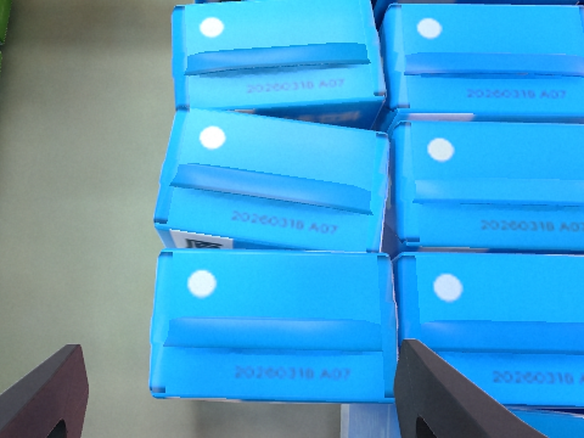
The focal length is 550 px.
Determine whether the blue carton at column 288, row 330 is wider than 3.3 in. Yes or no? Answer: No
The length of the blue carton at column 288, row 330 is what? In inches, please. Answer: 2.5 in
